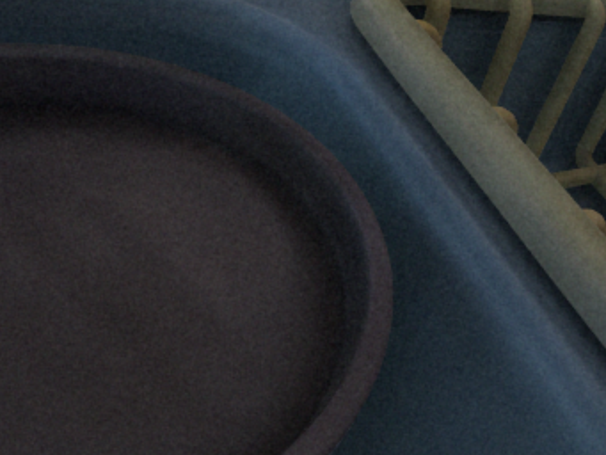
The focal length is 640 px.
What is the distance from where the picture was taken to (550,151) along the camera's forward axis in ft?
0.666

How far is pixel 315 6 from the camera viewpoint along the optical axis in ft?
0.423

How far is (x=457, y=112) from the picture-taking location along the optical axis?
10.0cm

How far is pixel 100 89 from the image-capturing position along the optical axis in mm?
95

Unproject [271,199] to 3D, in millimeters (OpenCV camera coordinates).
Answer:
(-3, -4, 94)

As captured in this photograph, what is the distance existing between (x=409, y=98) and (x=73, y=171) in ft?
0.179

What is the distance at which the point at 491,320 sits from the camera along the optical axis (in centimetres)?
8.8

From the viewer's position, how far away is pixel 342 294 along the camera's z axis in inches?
3.33

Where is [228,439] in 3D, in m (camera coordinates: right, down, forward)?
(-0.006, 0.021, 0.071)

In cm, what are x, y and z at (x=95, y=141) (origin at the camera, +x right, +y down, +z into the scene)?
(-2.5, -1.2, 9.4)

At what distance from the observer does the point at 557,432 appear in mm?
79

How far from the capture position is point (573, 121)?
196mm

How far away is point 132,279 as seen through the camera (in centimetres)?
8.1
